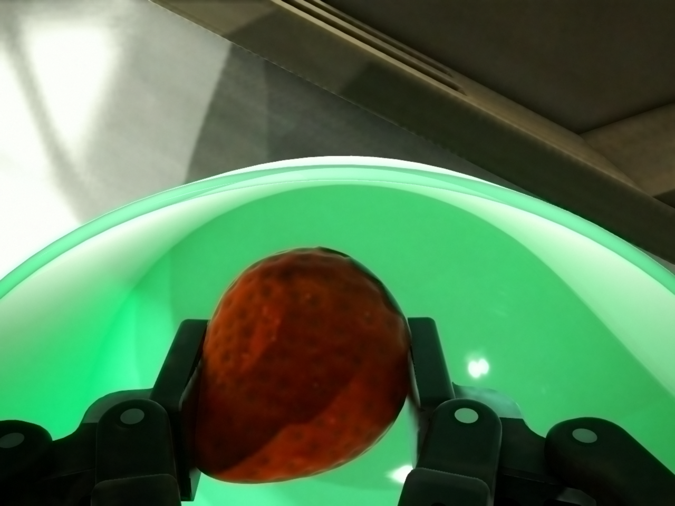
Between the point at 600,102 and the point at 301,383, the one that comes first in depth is the point at 301,383.
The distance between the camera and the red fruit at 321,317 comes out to 14.7 centimeters.
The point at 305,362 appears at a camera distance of 14.5 centimeters.
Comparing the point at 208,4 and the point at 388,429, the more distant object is the point at 388,429.
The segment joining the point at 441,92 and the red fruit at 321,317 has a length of 4.8 centimeters.
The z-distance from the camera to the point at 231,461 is 14.5 centimeters.
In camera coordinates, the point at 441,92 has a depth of 12.7 centimeters.
